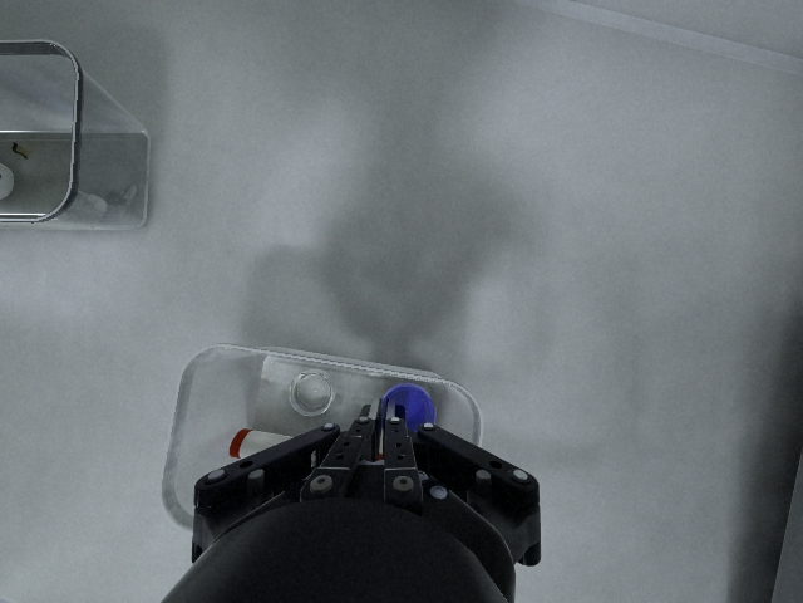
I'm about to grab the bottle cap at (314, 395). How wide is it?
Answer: 3.5 centimetres.
